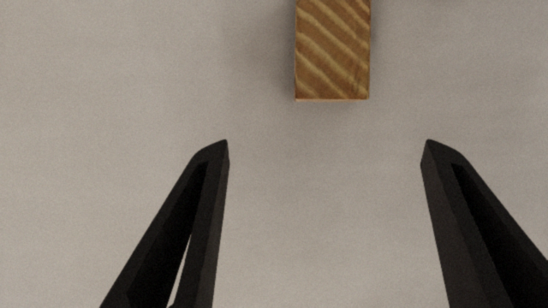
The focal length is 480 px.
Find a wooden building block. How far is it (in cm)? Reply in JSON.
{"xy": [346, 36], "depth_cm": 15.6}
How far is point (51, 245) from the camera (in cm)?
29.7
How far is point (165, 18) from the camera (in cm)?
16.6
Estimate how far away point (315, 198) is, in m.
0.247
